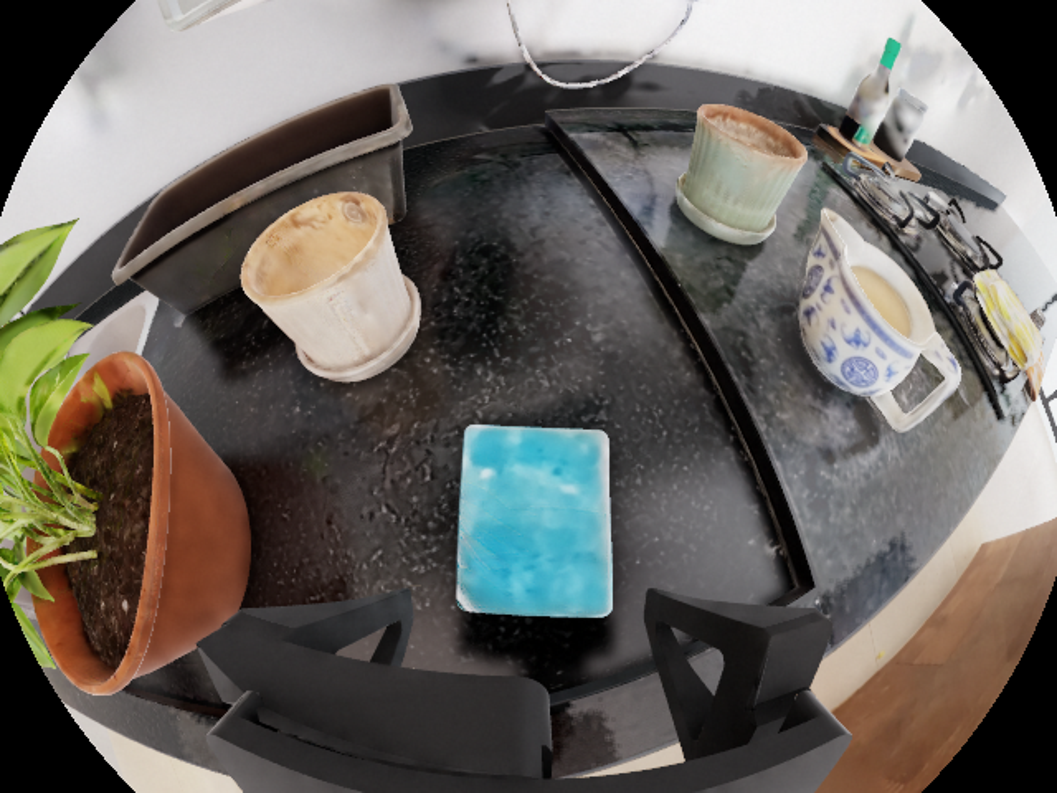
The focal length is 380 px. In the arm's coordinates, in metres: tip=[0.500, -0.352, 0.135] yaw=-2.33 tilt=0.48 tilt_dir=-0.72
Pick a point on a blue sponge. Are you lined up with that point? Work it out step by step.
Blue sponge: at (511, 542)
Spot straight below the gripper: (530, 600)
Error right in the image ≈ -0.010 m
Error up in the image ≈ 0.029 m
Image right, in the arm's axes = (cos(yaw), sin(yaw)) = (cos(-2.33), sin(-2.33)) = (-0.688, -0.725)
Image up, in the arm's axes = (-sin(yaw), cos(yaw)) = (0.725, -0.688)
Move = error right × image right + error up × image up = -0.010 × (-0.688, -0.725) + 0.029 × (0.725, -0.688) = (0.028, -0.013) m
New position = tip + move = (0.500, -0.352) + (0.028, -0.013) = (0.528, -0.365) m
Distance to move = √(0.028² + (-0.013)²) = 0.031 m
Lined up (within 0.02 m)? 0.031 ≥ 0.02, so no
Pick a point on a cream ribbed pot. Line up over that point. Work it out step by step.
Cream ribbed pot: at (306, 291)
Spot straight below the gripper: (530, 600)
Error right in the image ≈ -0.113 m
Error up in the image ≈ 0.137 m
Image right, in the arm's axes = (cos(yaw), sin(yaw)) = (cos(-2.33), sin(-2.33)) = (-0.688, -0.725)
Image up, in the arm's axes = (-sin(yaw), cos(yaw)) = (0.725, -0.688)
Move = error right × image right + error up × image up = -0.113 × (-0.688, -0.725) + 0.137 × (0.725, -0.688) = (0.177, -0.012) m
New position = tip + move = (0.500, -0.352) + (0.177, -0.012) = (0.677, -0.364) m
Distance to move = √(0.177² + (-0.012)²) = 0.177 m
Lined up to begin with (within 0.02 m)? 0.177 ≥ 0.02, so no
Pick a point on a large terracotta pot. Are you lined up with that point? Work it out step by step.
Large terracotta pot: at (149, 494)
Spot straight below the gripper: (530, 600)
Error right in the image ≈ -0.215 m
Error up in the image ≈ 0.025 m
Image right, in the arm's axes = (cos(yaw), sin(yaw)) = (cos(-2.33), sin(-2.33)) = (-0.688, -0.725)
Image up, in the arm's axes = (-sin(yaw), cos(yaw)) = (0.725, -0.688)
Move = error right × image right + error up × image up = -0.215 × (-0.688, -0.725) + 0.025 × (0.725, -0.688) = (0.166, 0.139) m
New position = tip + move = (0.500, -0.352) + (0.166, 0.139) = (0.666, -0.213) m
Distance to move = √(0.166² + 0.139²) = 0.217 m
Lined up (within 0.02 m)? 0.217 ≥ 0.02, so no
